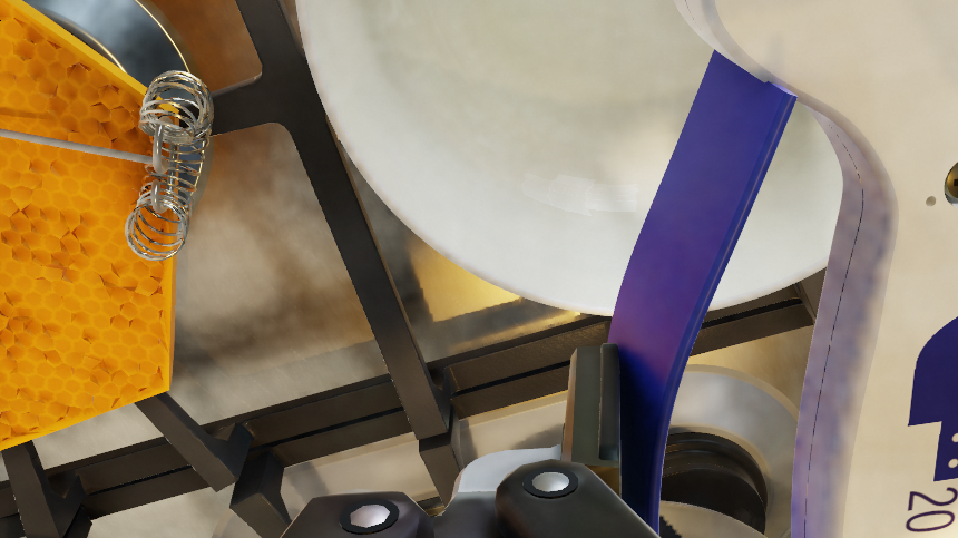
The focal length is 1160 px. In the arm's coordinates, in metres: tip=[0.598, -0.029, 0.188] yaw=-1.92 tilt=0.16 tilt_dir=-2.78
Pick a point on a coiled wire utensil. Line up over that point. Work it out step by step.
Coiled wire utensil: at (152, 126)
Going straight down, the gripper lands at: (636, 34)
Offset right in the image ~ -0.136 m
Offset up in the image ~ -0.009 m
Image right, in the arm's axes = (cos(yaw), sin(yaw)) = (cos(-1.92), sin(-1.92)) = (-0.342, -0.940)
Image up, in the arm's axes = (-sin(yaw), cos(yaw)) = (0.940, -0.342)
Move = offset right * image right + offset up * image up = -0.136 * (-0.342, -0.940) + (-0.009) * (0.940, -0.342) = (0.038, 0.131) m
Target = tip + move = (0.598, -0.029) + (0.038, 0.131) = (0.636, 0.102) m
Distance to move = sqrt(0.038**2 + 0.131**2) = 0.136 m
Lined up to begin with (within 0.02 m)? 0.136 >= 0.02, so no
